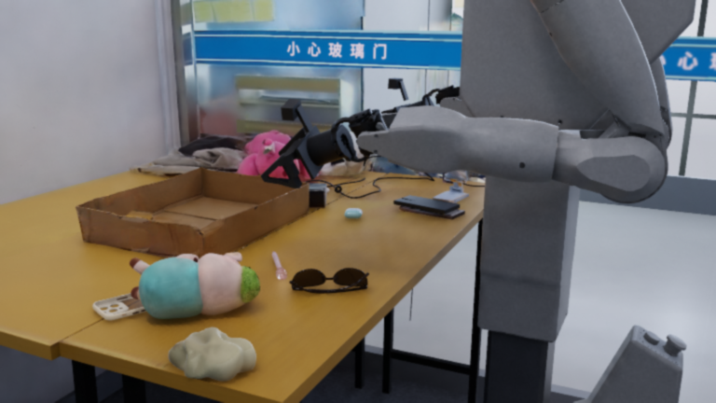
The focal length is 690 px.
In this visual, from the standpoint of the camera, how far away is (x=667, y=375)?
4.234 ft

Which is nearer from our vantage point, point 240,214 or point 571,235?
point 571,235

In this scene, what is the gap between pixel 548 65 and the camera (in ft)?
3.976

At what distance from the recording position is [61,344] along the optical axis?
1.053 meters

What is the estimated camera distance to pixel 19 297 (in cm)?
122.2

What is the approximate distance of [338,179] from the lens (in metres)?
2.180

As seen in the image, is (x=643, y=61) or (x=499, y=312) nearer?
(x=643, y=61)

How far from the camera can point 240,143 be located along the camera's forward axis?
7.880 feet

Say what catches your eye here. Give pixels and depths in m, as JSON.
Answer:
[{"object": "black sunglasses", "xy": [354, 275], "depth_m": 1.271}, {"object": "brown cardboard box", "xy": [208, 206], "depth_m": 1.815}, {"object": "white rimmed phone case", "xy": [127, 301], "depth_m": 1.204}]

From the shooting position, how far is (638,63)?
1.039 meters

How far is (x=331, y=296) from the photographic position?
1.246m

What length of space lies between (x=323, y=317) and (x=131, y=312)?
12.55 inches

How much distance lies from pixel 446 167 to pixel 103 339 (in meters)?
0.617

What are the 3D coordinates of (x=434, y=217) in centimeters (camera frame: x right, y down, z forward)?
(19.8, 4.2, 176.2)

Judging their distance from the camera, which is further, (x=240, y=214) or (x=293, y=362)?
(x=240, y=214)

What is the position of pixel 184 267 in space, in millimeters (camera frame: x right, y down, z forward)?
(-285, 108, 1125)

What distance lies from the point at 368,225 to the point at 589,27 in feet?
2.632

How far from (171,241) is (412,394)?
4.108 feet
